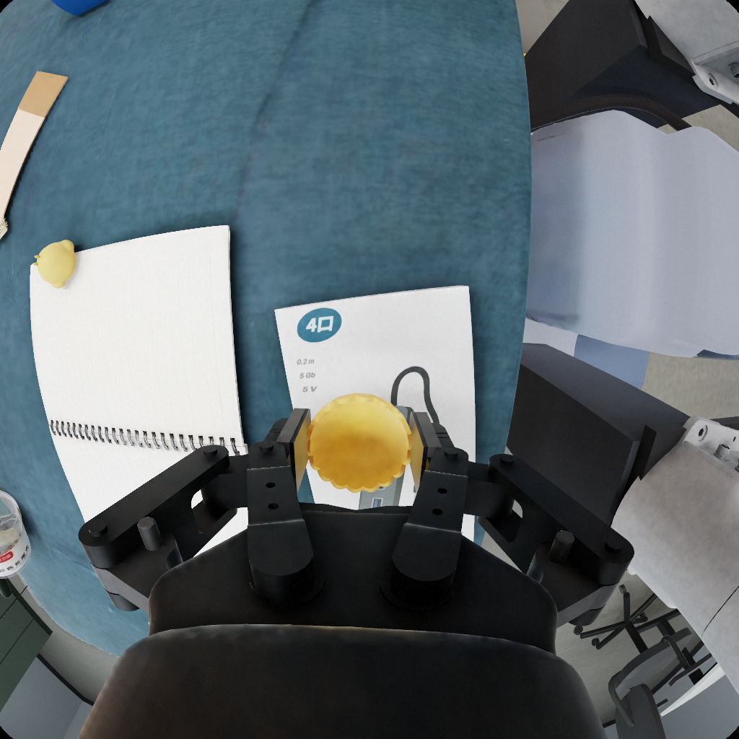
I need to know which is nearer the camera, the clear plastic jar @ [21, 551] or the yellow toy chick @ [61, 262]. Answer in a sentence. -> Between the yellow toy chick @ [61, 262] and the clear plastic jar @ [21, 551], the nearer to the camera turns out to be the yellow toy chick.
I need to know which is nearer the camera, the yellow toy eggshell @ [343, 448] or point [452, 704]. Answer in a sentence. -> Between point [452, 704] and the yellow toy eggshell @ [343, 448], the nearer to the camera turns out to be point [452, 704].
How far does the camera sit from point [97, 426]? Answer in a sentence. -> The photo places point [97, 426] at a depth of 0.224 meters.
Estimate the distance from the camera to point [42, 182]. Answer in a sentence. -> The camera sees point [42, 182] at a depth of 0.179 meters.
What's the camera depth reading for point [434, 60]? Answer in a sentence. -> The distance between the lens and point [434, 60] is 0.167 meters.
Let me check the distance from the yellow toy chick @ [61, 262] to the clear plastic jar @ [21, 551]. Answer in a sentence. -> The straight-line distance between the yellow toy chick @ [61, 262] and the clear plastic jar @ [21, 551] is 0.376 meters.
